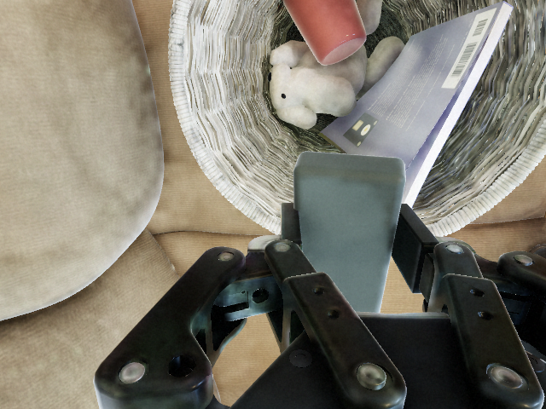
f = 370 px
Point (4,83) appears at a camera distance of 0.30 m.
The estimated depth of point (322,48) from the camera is 0.39 m.
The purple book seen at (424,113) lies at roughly 0.31 m from the camera.
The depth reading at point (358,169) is 0.14 m.
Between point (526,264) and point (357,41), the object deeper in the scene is point (357,41).
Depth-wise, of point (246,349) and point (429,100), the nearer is point (429,100).
